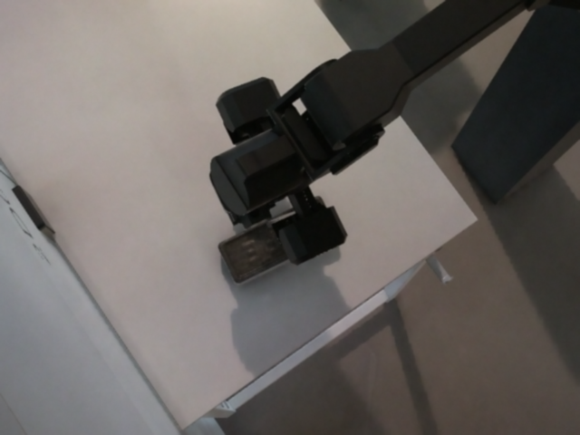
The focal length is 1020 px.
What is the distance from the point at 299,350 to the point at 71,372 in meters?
1.134

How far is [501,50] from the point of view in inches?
78.38

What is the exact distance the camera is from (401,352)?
1.877 meters

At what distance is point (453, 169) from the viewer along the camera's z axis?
1944mm

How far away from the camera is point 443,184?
3.803ft

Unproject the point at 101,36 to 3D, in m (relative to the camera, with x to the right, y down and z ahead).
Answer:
(-0.220, -0.210, 1.190)

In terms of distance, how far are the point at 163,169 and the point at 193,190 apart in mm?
42

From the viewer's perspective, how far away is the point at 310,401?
1859 millimetres

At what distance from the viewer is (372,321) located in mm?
1887

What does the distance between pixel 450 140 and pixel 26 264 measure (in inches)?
49.30

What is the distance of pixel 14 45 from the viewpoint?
118.7 centimetres

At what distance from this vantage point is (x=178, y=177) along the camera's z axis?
3.800 feet

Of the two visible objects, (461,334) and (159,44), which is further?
(461,334)

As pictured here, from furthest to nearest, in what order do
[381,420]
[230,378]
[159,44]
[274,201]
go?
1. [381,420]
2. [159,44]
3. [230,378]
4. [274,201]

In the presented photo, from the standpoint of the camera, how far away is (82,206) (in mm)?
1151

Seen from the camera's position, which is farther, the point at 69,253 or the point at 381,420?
the point at 381,420

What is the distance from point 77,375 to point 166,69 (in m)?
0.551

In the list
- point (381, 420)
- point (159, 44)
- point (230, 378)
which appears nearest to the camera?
point (230, 378)

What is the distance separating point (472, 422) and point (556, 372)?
182 millimetres

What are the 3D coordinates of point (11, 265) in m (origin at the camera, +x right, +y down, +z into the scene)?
(-0.205, 0.035, 0.752)

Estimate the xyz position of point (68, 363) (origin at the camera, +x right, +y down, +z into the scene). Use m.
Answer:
(-0.153, 0.101, 0.705)

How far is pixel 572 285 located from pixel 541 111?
0.536m

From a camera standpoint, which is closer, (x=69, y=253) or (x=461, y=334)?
(x=69, y=253)
